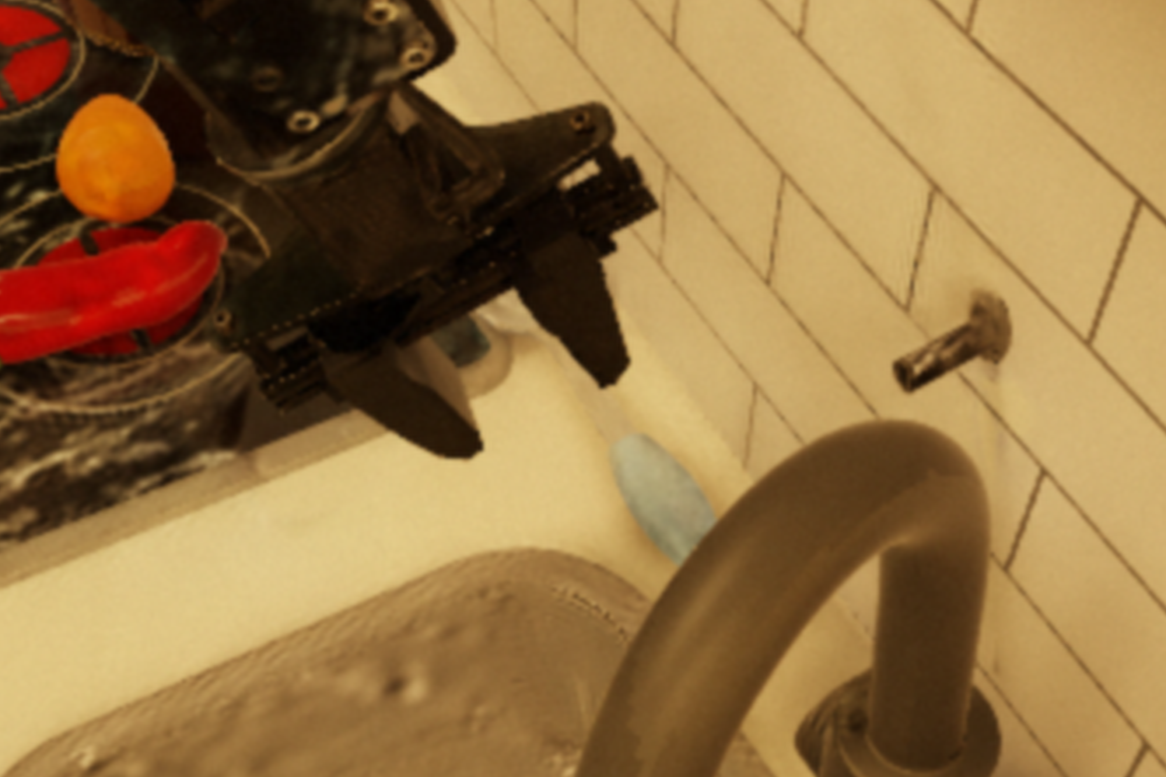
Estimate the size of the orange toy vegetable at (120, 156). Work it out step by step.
True span ≈ 3.3 cm
Edge pixels: (73, 204), (153, 124)
Span in pixels = √((153 - 73)² + (204 - 124)²) = 113 px
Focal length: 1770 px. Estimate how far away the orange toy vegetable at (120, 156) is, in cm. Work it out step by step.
Distance from the camera = focal length × true span / span in pixels = 1770 × 3.3 / 113 = 51.7 cm
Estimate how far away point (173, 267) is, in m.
0.496
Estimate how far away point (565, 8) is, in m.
0.478
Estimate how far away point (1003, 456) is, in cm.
37.5
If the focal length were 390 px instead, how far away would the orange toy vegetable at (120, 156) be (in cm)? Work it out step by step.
Distance from the camera = focal length × true span / span in pixels = 390 × 3.3 / 113 = 11.4 cm
